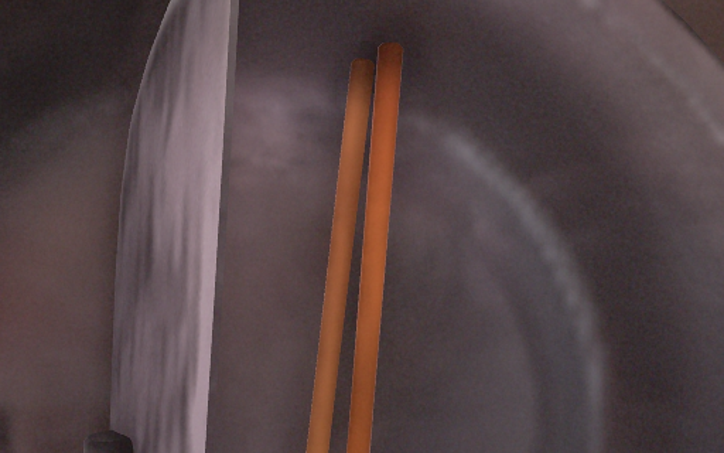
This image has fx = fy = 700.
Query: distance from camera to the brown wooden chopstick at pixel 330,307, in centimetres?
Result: 21 centimeters
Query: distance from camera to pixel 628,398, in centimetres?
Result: 23 centimeters
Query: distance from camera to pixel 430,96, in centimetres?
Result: 22 centimeters
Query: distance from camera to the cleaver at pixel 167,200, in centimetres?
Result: 19 centimeters
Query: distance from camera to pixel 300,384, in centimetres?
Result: 24 centimeters
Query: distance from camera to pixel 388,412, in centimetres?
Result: 24 centimeters
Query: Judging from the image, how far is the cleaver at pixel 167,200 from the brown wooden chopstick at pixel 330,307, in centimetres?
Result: 6 centimeters
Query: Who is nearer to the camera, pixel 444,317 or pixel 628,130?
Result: pixel 628,130
